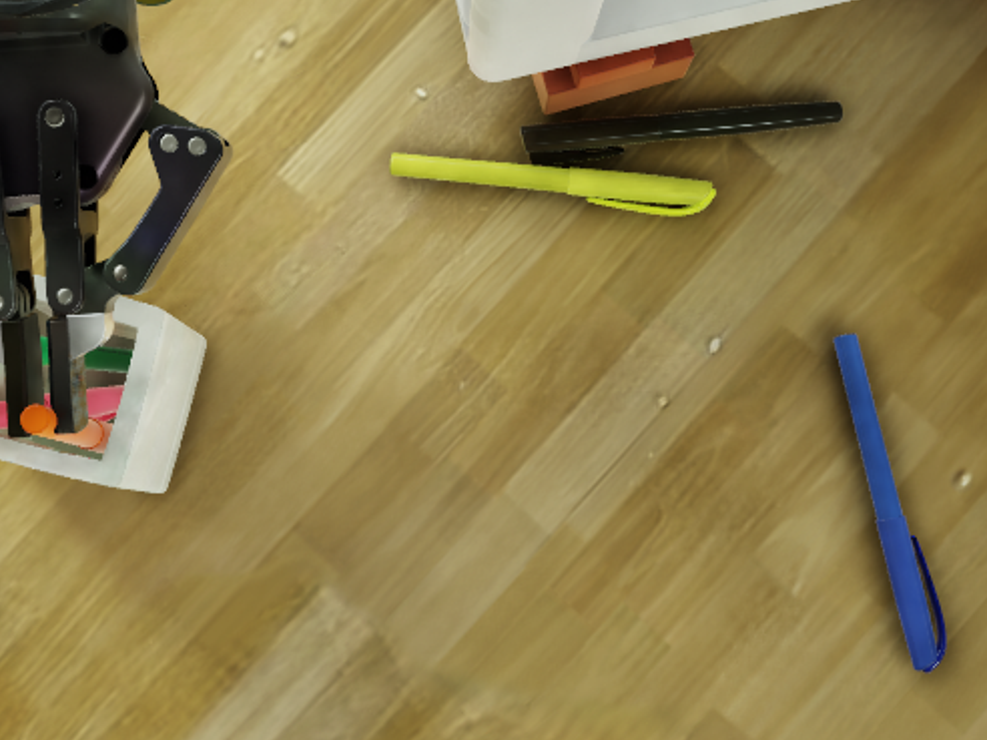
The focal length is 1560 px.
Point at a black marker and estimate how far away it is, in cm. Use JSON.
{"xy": [640, 129], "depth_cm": 66.0}
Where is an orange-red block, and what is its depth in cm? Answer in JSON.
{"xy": [564, 89], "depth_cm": 64.3}
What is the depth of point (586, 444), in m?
0.650
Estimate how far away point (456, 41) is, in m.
0.683
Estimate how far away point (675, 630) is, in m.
0.636
